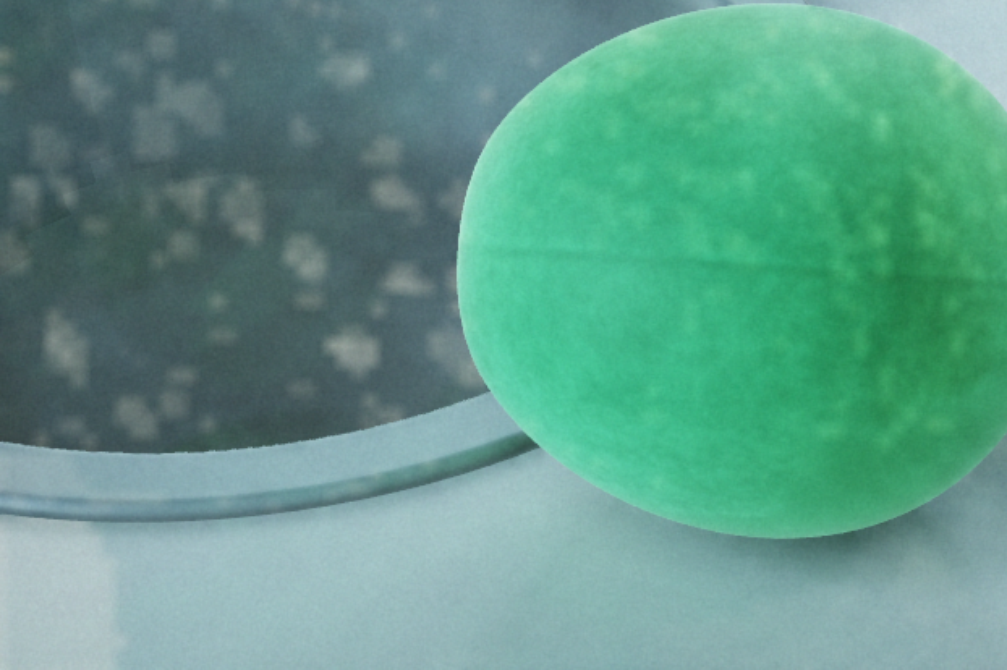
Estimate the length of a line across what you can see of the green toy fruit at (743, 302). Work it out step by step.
Actual size: about 6.2 cm
Opposite edges: (641, 508), (883, 22)
Size in pixels = sqrt((883 - 641)^2 + (508 - 22)^2) = 543 px
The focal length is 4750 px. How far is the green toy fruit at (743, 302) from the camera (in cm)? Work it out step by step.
Depth = focal length * actual size / size in pixels = 4750 * 6.2 / 543 = 54.2 cm
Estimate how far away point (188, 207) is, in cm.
70.7
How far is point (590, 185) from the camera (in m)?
0.53
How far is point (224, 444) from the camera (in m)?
0.69
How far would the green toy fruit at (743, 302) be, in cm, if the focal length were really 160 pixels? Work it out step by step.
Depth = focal length * actual size / size in pixels = 160 * 6.2 / 543 = 1.8 cm
